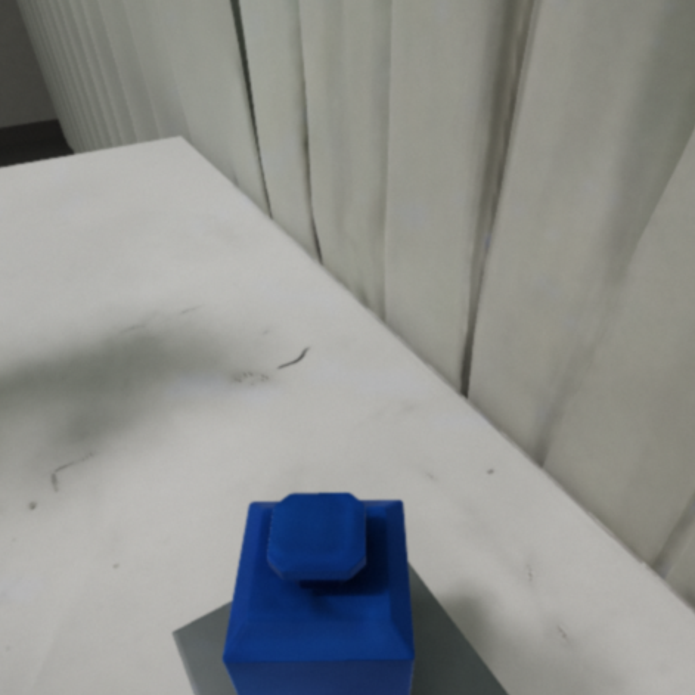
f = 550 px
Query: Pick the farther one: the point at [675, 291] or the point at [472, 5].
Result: the point at [472, 5]
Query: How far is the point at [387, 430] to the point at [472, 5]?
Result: 252 millimetres
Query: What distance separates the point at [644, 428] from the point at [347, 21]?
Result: 342 millimetres
